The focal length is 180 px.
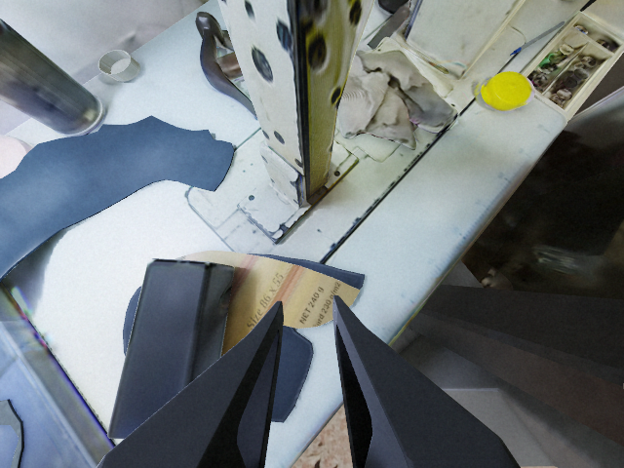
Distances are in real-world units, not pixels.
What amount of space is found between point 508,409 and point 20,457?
73.8 cm

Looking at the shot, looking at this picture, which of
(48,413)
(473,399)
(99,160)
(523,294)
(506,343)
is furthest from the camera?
(473,399)

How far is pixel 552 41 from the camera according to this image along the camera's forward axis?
0.911 ft

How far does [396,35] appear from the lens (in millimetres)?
276

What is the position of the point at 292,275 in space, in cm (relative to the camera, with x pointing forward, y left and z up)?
(19.8, 2.1, -4.4)

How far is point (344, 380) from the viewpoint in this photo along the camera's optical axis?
0.08 meters

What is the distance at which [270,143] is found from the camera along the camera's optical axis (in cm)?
15.5

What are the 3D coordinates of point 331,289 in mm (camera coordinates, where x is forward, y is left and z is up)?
(195, -21, -58)

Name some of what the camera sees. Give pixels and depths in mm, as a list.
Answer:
- dark grey cylinder (68, 105): 214 mm
- grey rag (376, 104): 217 mm
- white sewing machine (266, 206): 210 mm

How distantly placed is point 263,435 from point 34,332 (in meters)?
0.29

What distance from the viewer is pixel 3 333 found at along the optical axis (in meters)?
0.17

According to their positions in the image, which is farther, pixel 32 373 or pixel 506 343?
pixel 506 343

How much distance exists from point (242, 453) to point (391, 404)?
66 millimetres

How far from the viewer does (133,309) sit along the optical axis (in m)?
0.19

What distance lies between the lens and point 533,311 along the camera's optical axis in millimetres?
280

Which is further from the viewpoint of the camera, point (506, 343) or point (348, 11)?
point (506, 343)

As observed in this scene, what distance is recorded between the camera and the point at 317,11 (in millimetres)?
63

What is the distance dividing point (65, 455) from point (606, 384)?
0.50 metres
